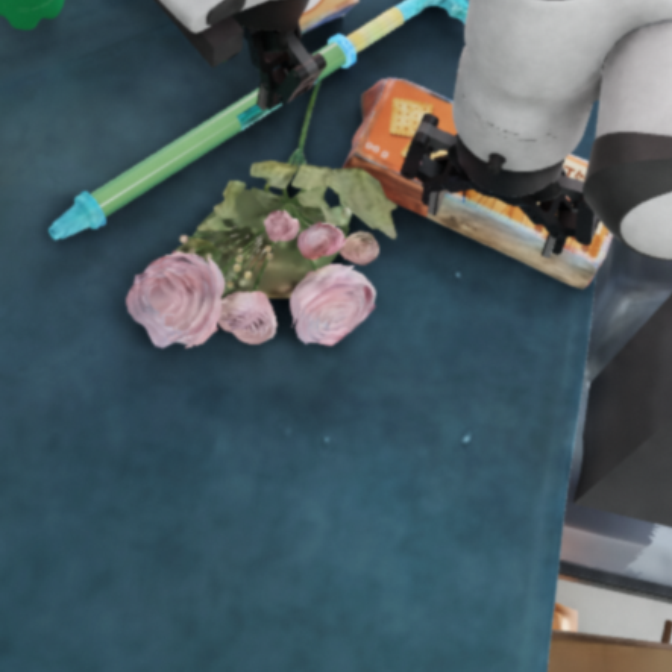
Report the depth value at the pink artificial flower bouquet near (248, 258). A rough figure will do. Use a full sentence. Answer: The image puts the pink artificial flower bouquet near (248, 258) at a depth of 109 cm.
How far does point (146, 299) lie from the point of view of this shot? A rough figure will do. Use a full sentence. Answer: The distance between the lens and point (146, 299) is 102 cm.
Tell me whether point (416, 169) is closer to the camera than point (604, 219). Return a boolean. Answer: false
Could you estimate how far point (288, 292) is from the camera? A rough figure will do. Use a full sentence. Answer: Point (288, 292) appears at a camera distance of 108 cm.
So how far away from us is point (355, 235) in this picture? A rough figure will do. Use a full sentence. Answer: The distance from the camera to point (355, 235) is 106 cm.
